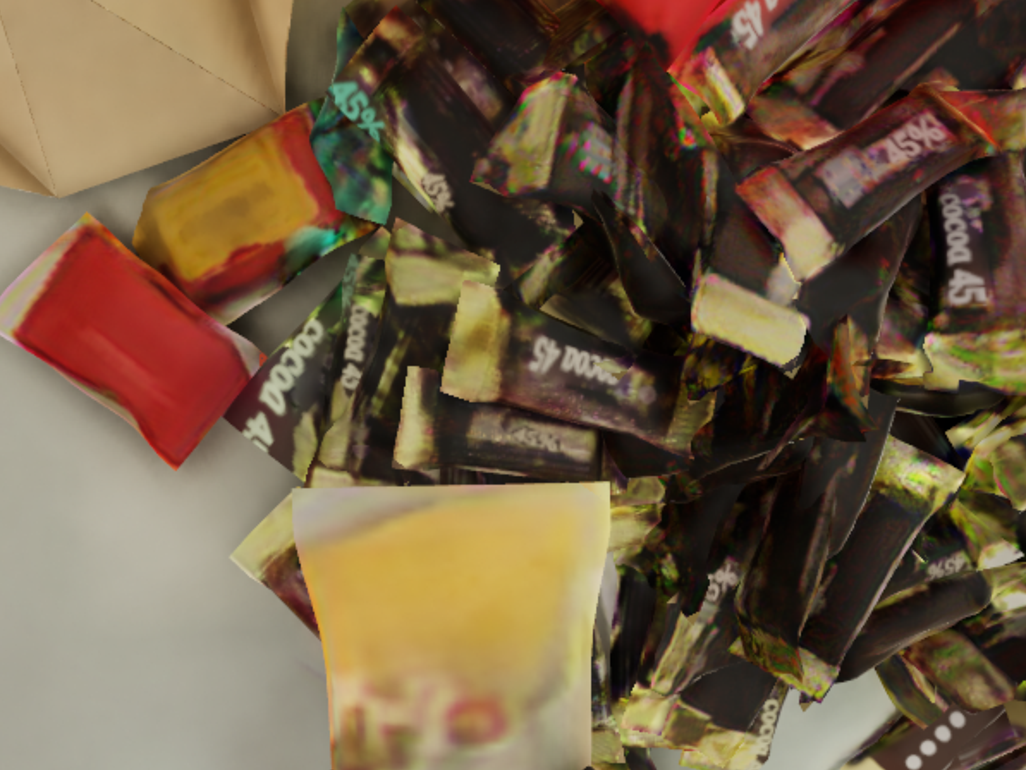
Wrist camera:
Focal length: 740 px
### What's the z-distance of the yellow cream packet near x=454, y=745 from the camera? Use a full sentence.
The yellow cream packet near x=454, y=745 is at a depth of 9.3 cm.

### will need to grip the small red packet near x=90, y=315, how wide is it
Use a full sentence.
The small red packet near x=90, y=315 measures 3.5 cm across.

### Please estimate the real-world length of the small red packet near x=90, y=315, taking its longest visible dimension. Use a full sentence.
Physically, the small red packet near x=90, y=315 is about 5.9 cm in length.

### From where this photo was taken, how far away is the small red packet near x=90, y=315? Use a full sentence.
The depth of the small red packet near x=90, y=315 is 18.4 cm.

